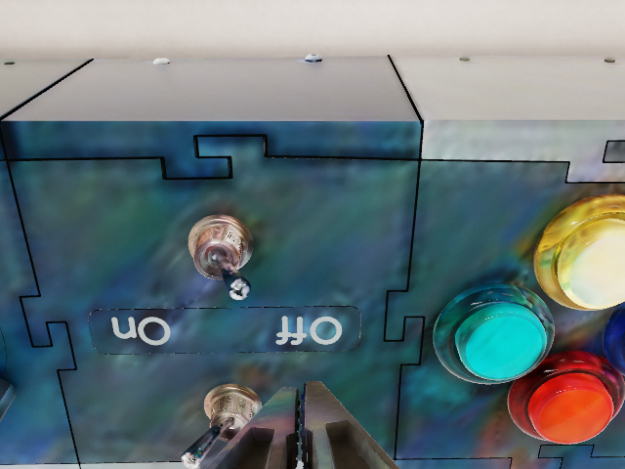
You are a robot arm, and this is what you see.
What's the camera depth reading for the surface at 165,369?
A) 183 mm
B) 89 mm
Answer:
A)
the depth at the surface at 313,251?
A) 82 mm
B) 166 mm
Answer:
B)
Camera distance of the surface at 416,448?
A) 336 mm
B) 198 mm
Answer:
B)
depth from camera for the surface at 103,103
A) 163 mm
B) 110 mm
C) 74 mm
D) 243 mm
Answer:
A)
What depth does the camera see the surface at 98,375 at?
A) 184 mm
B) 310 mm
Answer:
A)
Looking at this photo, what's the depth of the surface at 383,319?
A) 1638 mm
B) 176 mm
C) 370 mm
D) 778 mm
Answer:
B)
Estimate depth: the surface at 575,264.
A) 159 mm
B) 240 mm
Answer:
A)
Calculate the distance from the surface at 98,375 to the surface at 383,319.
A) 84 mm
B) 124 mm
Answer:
A)
